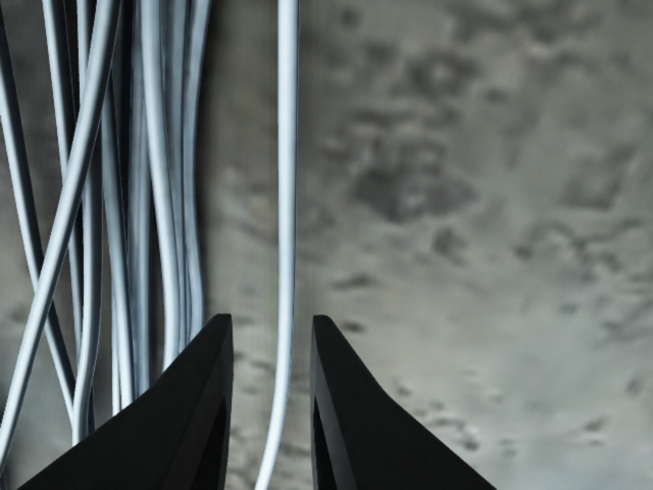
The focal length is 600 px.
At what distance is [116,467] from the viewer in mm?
61

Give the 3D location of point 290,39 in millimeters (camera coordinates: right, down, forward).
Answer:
(-6, -33, 97)

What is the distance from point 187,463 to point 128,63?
7.2 cm

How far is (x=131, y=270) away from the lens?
0.435 ft

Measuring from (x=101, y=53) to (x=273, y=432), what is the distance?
0.10 m

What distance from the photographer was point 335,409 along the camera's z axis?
7.5 cm

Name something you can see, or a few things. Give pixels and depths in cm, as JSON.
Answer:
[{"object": "single silver wire", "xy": [287, 309], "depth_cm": 12.8}]

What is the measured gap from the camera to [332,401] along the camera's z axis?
77 millimetres

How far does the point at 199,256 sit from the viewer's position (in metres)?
0.13

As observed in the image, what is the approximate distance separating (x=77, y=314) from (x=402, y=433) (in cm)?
9.8

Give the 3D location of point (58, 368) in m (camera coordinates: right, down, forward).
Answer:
(-0.064, 0.029, 0.143)

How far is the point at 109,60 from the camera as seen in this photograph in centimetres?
9.4

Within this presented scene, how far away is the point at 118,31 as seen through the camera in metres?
0.10

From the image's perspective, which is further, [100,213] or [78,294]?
[78,294]

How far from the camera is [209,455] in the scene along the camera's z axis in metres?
0.10

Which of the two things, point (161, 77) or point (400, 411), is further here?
point (161, 77)

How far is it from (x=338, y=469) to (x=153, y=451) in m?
0.02

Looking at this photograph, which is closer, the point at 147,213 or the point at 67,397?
the point at 147,213
